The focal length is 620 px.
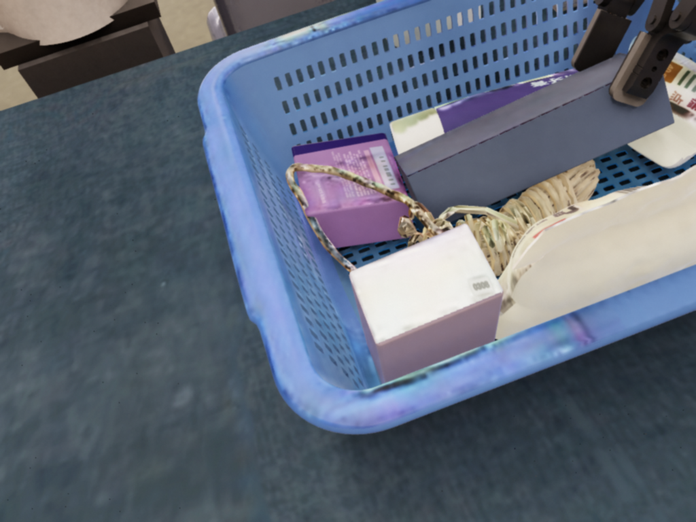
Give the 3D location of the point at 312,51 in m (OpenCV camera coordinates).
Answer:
(-0.023, -0.136, 0.400)

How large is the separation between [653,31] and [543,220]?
4.82 inches

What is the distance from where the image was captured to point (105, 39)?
0.639 meters

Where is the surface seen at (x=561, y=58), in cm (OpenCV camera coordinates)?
(15.6, -14.9, 45.2)

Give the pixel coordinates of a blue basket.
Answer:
(314, 301)

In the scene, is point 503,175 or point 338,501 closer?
point 338,501

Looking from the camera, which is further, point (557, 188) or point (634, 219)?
point (557, 188)

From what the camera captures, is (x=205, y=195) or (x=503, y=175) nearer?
(x=503, y=175)

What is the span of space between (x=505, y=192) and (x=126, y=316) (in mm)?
264

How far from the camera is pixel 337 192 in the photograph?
1.268ft

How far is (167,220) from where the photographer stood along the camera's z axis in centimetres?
46.8

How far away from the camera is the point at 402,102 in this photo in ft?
1.441

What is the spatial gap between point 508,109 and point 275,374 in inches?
9.45

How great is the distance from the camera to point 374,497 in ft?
1.063

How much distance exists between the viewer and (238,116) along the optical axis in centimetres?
39.3

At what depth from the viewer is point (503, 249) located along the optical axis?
35.8cm

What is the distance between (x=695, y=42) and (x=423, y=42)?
0.181 meters

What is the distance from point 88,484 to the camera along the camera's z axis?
0.355 metres
